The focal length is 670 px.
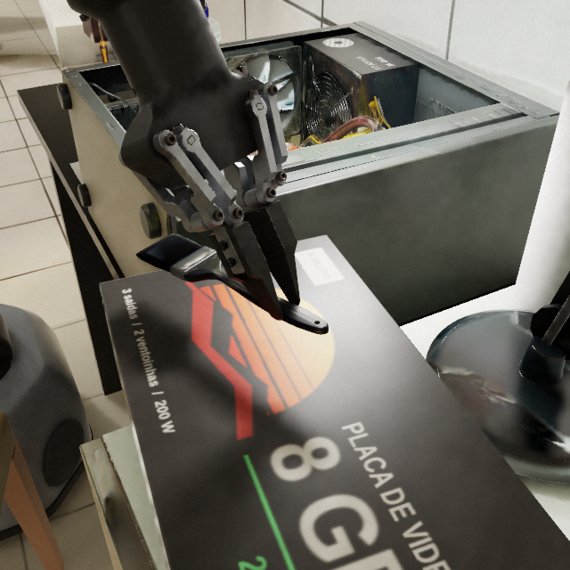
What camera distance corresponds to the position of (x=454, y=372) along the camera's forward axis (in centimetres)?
47.1

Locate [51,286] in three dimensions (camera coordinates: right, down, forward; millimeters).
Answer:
(-712, 4, 2025)

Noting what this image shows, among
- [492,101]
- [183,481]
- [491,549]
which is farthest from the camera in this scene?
[492,101]

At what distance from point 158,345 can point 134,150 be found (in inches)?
5.32

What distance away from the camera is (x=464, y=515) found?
309 mm

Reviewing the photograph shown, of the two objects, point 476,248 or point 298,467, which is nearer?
point 298,467

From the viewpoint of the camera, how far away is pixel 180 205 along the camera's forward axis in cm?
33.8

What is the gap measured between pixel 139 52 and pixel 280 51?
56.8 centimetres

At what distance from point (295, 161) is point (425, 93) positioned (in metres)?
0.33

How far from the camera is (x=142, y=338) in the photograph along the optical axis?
1.343ft

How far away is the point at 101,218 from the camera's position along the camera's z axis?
789 millimetres

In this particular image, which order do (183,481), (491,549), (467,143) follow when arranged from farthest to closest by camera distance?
(467,143), (183,481), (491,549)

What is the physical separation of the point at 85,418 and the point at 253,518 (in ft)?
3.96

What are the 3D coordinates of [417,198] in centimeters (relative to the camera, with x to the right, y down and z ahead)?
(11.9, -7.8, 60.1)

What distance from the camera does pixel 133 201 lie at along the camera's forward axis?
0.60m

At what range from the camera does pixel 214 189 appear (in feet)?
1.08

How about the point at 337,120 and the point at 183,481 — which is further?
the point at 337,120

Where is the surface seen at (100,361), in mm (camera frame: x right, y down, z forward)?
(-443, 182, 1593)

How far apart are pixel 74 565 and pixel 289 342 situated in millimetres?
1111

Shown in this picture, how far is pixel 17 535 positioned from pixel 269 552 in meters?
1.25

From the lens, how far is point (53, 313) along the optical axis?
192.0cm

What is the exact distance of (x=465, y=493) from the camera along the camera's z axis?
0.32 m

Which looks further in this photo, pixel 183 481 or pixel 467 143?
pixel 467 143
